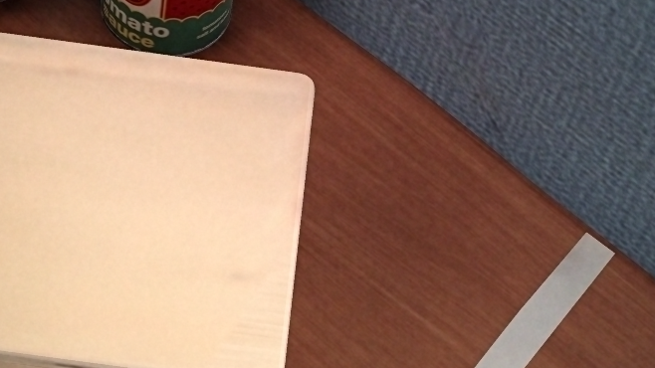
the surface at (445,100) distance to camera:
111.2 centimeters
spatial distance the surface at (301,33) to the surface at (445,100):
7.7 centimeters
measured depth of the surface at (301,33):
112.9 centimeters
